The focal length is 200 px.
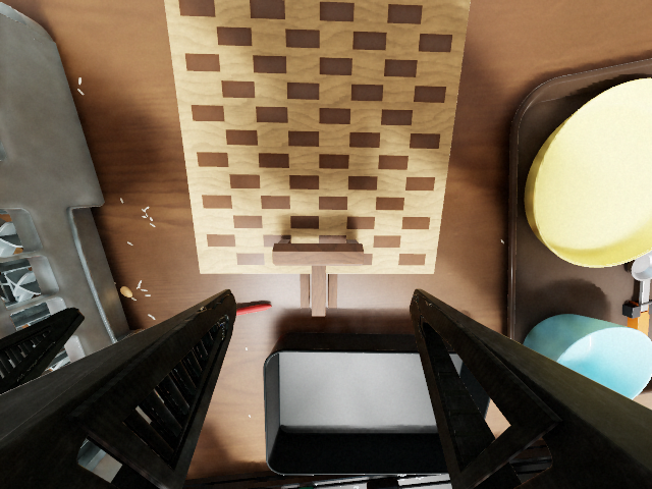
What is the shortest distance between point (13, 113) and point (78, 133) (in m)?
0.04

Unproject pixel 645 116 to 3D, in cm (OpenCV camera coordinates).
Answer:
(33.2, -13.3, 21.0)

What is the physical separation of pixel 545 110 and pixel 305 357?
1.282 ft

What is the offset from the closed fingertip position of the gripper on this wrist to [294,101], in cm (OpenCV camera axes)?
(-1.9, -12.7, 4.2)

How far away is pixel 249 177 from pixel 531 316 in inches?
14.64

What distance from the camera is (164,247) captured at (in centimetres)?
23.6

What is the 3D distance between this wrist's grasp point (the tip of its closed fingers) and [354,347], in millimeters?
162

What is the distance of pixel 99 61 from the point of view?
0.640 feet

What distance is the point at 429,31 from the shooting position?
13.3cm

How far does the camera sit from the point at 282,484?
0.979 feet

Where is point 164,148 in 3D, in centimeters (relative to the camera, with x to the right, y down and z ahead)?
(-17.0, -10.1, 21.3)

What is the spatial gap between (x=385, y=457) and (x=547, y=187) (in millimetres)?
394

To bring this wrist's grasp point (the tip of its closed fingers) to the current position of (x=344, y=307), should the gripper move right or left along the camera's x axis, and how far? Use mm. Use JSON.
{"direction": "right", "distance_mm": 26}

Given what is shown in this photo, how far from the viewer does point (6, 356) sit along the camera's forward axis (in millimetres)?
117

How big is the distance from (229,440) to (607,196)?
58.1cm

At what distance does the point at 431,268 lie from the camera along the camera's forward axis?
16.9 centimetres

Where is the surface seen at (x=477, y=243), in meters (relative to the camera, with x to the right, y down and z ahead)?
(0.183, -0.001, 0.244)

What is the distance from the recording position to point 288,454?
275 mm

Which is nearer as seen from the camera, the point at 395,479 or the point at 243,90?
the point at 243,90

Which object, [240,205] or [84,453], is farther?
[84,453]

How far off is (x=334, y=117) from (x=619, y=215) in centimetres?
34.9

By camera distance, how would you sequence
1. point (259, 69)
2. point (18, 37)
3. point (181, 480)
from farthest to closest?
point (18, 37) → point (259, 69) → point (181, 480)

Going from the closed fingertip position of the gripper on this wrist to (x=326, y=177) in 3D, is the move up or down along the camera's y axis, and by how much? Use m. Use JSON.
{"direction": "up", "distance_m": 0.078}

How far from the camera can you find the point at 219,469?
0.31 metres

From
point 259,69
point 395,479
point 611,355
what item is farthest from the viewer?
point 395,479

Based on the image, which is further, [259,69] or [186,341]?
[259,69]

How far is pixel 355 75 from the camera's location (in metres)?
0.14
